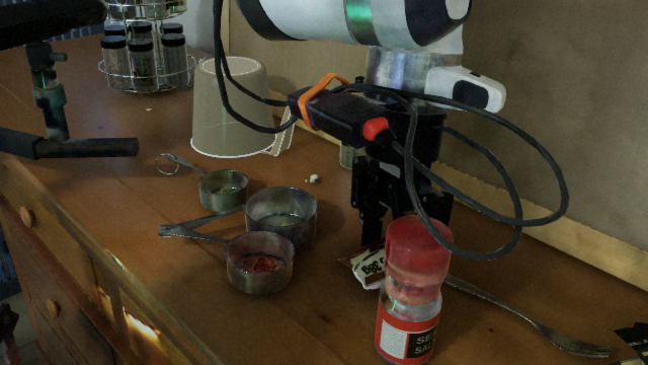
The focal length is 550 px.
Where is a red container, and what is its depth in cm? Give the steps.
Location: (407, 317)
Endpoints: (377, 313), (438, 323)
Apparent size = sqrt((438 - 377)^2 + (323 - 313)^2) = 62 px
True size ≈ 5.2 cm
Depth = focal length * true size / apparent size = 550 * 5.2 / 62 = 46.1 cm
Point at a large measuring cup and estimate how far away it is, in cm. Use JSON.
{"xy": [304, 207], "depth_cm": 66.7}
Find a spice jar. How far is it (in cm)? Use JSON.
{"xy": [173, 60], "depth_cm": 99.6}
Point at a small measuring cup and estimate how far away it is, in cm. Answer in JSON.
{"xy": [223, 179], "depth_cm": 72.8}
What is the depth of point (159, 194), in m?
0.719
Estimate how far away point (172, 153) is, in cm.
82.0
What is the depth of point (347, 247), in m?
0.630
